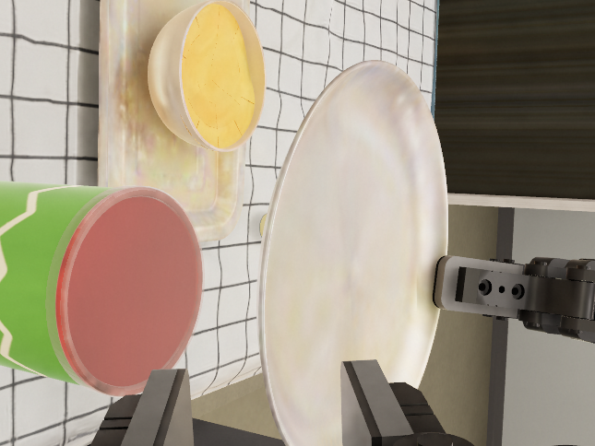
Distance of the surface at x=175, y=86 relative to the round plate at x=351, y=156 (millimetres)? 327 millimeters.
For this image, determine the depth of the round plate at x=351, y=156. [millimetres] 263 millimeters.
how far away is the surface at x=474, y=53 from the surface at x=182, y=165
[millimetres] 968 millimeters.
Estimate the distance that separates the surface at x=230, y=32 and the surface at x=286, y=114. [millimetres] 185 millimeters.
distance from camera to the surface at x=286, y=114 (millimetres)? 800 millimeters.
